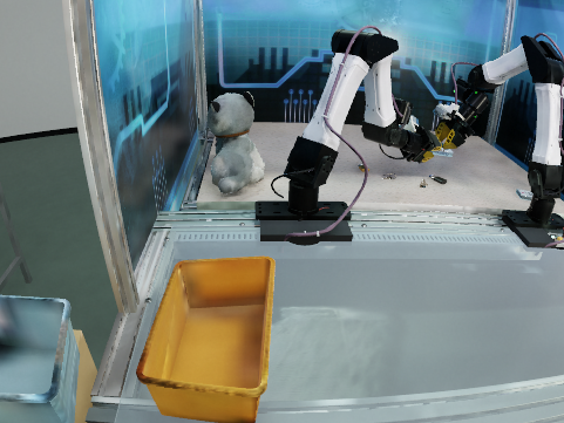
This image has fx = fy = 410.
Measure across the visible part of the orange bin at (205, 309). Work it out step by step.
Real size: about 14.2 cm
Opposite edges: (150, 330), (270, 342)
Size in pixels = sqrt((270 - 150)^2 + (342 - 330)^2) = 121 px
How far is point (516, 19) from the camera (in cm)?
115.9
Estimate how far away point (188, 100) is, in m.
1.23
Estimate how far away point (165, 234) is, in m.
0.81
